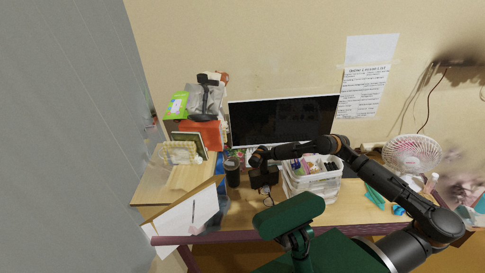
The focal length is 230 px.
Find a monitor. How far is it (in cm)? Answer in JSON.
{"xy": [274, 118], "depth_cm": 116.6}
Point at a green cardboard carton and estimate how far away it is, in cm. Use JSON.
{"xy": [177, 113], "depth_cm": 110.2}
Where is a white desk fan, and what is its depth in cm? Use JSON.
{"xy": [409, 142], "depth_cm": 107.7}
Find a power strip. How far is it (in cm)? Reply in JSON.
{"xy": [376, 148], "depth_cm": 140.3}
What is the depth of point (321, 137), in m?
0.766
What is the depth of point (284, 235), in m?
0.464
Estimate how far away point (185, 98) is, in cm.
106.9
